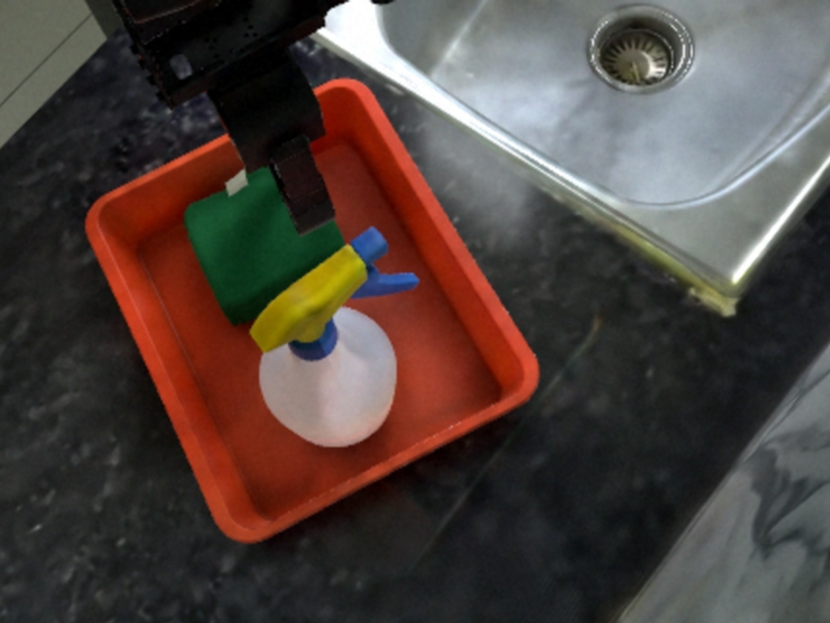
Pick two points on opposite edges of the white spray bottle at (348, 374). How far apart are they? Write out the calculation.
Actual size ≈ 9.3 cm
Opposite edges: (276, 418), (392, 349)
Size in the image = √((392 - 276)² + (418 - 349)²) = 135 px
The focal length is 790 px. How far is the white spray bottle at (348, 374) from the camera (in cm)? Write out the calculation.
Depth = focal length · actual size / size in the image = 790 · 9.3 / 135 = 54.4 cm
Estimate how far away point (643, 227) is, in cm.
62.3
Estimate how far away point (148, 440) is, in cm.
62.0
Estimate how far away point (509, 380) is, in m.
0.570
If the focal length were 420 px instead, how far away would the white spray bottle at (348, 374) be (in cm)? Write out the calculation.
Depth = focal length · actual size / size in the image = 420 · 9.3 / 135 = 28.9 cm
